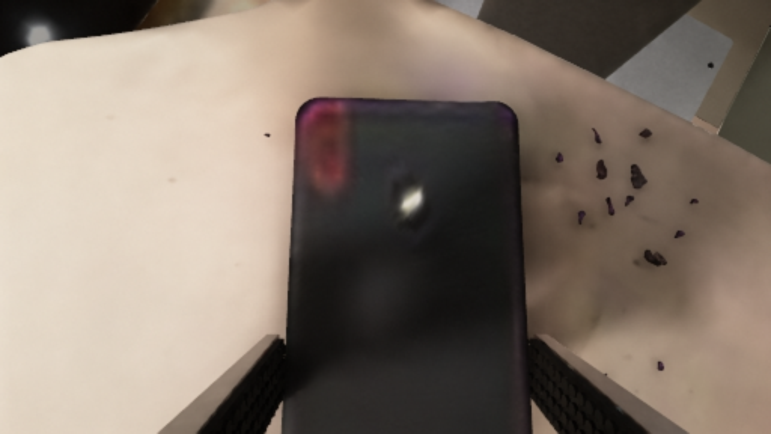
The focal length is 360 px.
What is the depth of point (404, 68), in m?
0.156
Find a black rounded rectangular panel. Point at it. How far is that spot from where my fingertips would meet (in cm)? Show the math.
Where the fingertips would meet: at (404, 353), depth: about 13.5 cm
Black rounded rectangular panel: at (399, 256), depth: about 12.4 cm
Ahead = object depth - fingertip depth = 12.4 - 13.5 = -1.1 cm
Right of the fingertips: about -0.2 cm
Down from the fingertips: about -3.7 cm
Total distance = sqrt(ahead^2 + right^2 + down^2) = sqrt((-1.1)^2 + (-0.2)^2 + (-3.7)^2) = 3.9 cm
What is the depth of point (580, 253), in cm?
14.7
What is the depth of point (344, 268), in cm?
12.3
